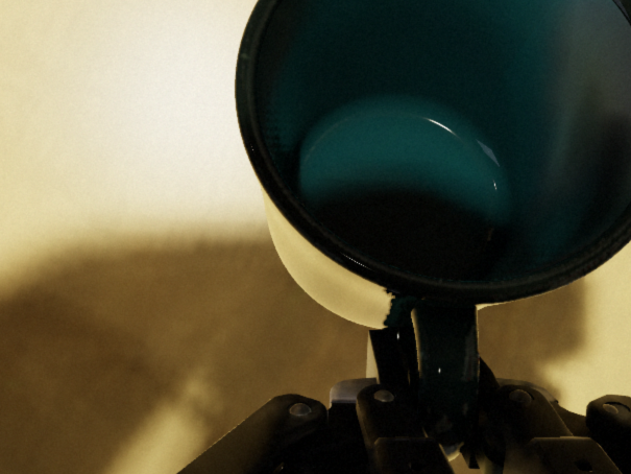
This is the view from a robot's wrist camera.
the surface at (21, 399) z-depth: 27.1 cm
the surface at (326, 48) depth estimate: 17.4 cm
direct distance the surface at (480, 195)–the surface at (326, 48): 8.5 cm
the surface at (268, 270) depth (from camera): 27.4 cm
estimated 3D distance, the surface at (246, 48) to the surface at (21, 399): 22.5 cm
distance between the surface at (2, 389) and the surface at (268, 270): 14.0 cm
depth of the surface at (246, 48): 13.1 cm
